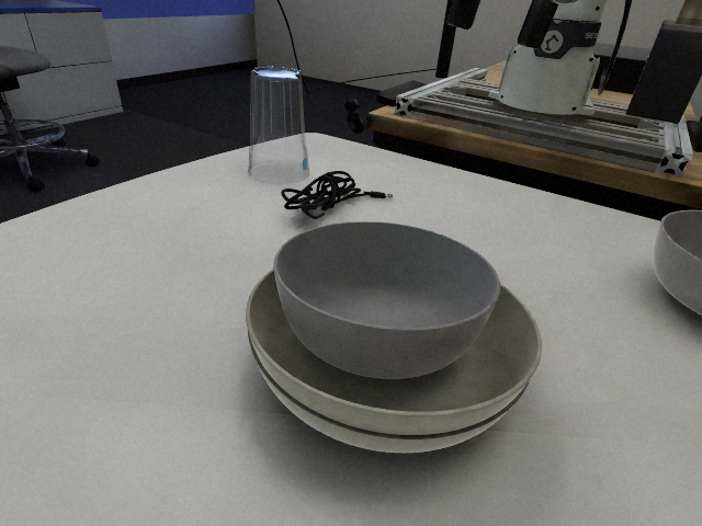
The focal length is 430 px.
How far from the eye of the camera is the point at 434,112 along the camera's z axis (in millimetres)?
825

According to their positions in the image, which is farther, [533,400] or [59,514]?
[533,400]

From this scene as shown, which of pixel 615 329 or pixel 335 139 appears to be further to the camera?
pixel 335 139

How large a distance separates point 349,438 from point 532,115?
2.456 ft

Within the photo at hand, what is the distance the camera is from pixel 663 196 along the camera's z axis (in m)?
0.671

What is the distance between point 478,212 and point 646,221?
9.51 inches

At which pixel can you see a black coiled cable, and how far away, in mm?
[306,192], 561 mm

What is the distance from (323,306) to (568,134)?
0.576 m

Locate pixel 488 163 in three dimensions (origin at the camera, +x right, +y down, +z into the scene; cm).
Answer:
(26.0, -18.8, 81.4)

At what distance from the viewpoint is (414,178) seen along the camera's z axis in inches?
27.17

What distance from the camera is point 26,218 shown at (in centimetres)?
50.4

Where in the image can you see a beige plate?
(344, 431)

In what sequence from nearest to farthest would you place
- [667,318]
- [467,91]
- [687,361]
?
[687,361], [667,318], [467,91]

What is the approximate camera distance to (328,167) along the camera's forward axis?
70.5cm

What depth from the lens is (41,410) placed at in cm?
29.4

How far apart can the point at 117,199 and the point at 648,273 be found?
65.5cm

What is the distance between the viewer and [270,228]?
523 millimetres

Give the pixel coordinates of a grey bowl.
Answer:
(410, 295)

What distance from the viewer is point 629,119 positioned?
2.757 feet

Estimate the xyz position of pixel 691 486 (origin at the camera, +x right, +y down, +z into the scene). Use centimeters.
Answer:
(22.1, 14.5, 28.0)
